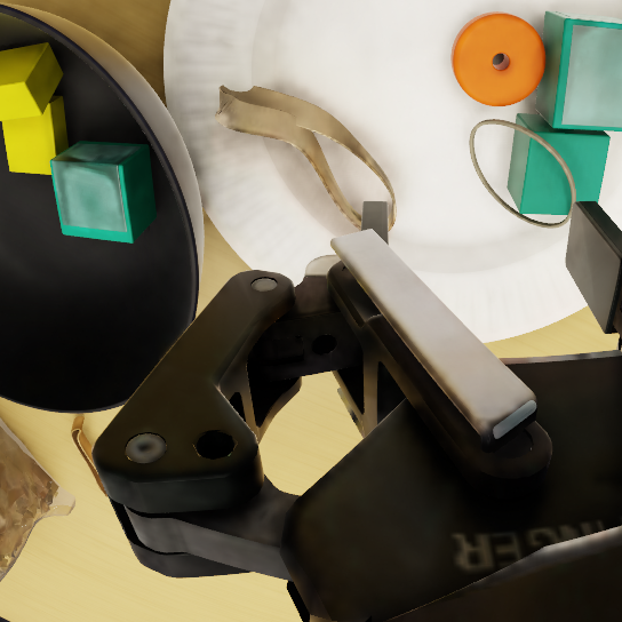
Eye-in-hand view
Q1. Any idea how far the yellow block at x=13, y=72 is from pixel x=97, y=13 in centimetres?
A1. 4.4

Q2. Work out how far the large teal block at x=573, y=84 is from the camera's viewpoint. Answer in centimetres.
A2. 17.9

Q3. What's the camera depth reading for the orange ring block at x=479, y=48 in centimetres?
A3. 19.1

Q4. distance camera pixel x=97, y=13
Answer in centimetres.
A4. 21.0

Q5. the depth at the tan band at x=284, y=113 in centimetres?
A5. 21.2

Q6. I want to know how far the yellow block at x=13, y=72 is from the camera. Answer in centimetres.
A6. 19.5

